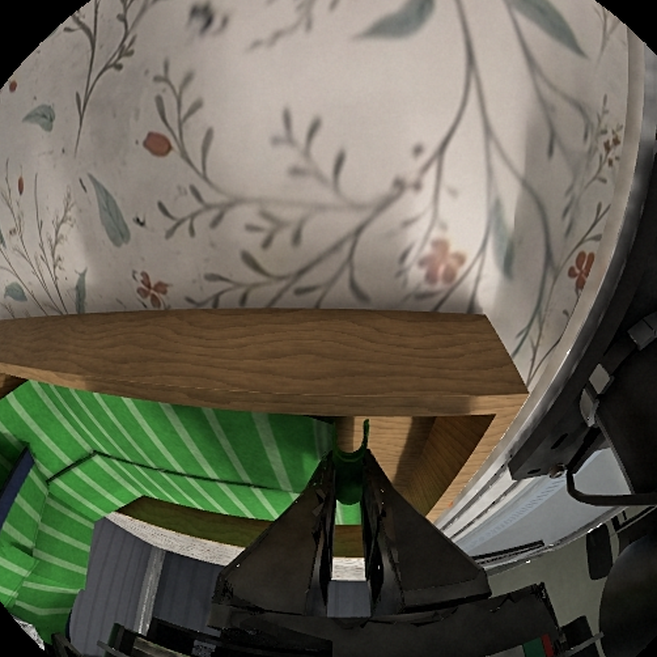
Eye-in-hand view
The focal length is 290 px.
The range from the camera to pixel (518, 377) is 7.0 cm.
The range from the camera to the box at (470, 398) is 6.7 cm.
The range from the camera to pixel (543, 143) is 5.9 cm.
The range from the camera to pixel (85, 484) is 17.5 cm.
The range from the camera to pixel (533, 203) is 7.1 cm.
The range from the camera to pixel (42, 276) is 9.7 cm.
